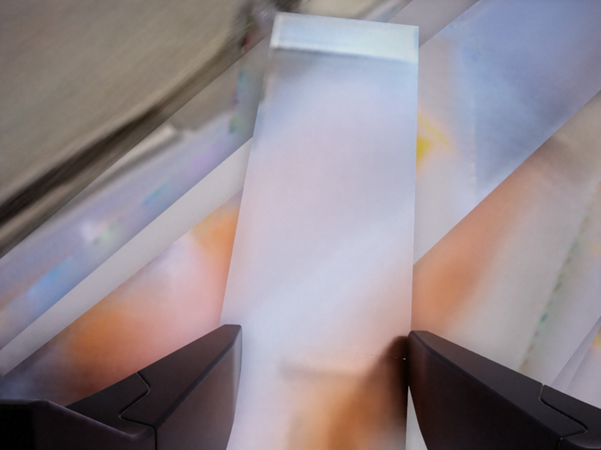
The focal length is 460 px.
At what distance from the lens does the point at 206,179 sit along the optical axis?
0.127 meters

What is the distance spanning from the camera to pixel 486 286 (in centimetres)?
11.8

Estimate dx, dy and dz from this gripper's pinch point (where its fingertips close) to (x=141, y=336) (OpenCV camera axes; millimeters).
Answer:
(-43, -2, 4)

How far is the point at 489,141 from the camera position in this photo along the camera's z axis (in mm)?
129

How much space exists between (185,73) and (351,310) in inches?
3.26

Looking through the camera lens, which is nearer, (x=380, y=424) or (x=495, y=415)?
(x=495, y=415)

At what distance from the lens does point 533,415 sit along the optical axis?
60mm

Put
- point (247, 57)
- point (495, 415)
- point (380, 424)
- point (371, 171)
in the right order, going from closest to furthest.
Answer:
point (495, 415) → point (380, 424) → point (371, 171) → point (247, 57)

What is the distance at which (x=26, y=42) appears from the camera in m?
0.086

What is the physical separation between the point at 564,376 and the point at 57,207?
14.5 cm

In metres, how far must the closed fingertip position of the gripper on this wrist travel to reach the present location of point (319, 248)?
0.025

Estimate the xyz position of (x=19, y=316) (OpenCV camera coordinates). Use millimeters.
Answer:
(-74, 24, 120)

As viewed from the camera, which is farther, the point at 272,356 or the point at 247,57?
the point at 247,57

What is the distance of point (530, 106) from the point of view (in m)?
0.133

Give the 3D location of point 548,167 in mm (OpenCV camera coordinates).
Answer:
(70, -16, 129)

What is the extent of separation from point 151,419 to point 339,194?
7.7cm

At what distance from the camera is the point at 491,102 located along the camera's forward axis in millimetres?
133

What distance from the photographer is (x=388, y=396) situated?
0.341 feet

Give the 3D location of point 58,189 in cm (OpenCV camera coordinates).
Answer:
(-6.7, -1.0, 12.7)

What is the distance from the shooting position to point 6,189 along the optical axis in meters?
0.111

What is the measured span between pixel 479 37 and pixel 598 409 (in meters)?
0.115

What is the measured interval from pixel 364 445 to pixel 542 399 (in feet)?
0.153

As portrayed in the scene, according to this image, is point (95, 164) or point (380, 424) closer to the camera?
point (380, 424)

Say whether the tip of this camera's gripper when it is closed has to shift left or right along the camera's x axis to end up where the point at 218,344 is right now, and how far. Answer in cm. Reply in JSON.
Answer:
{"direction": "left", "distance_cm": 2.0}

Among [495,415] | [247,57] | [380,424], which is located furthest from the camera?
[247,57]

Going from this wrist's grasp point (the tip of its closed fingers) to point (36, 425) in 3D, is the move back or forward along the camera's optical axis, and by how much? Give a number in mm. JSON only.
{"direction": "back", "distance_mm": 74}

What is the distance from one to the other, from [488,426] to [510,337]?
52mm
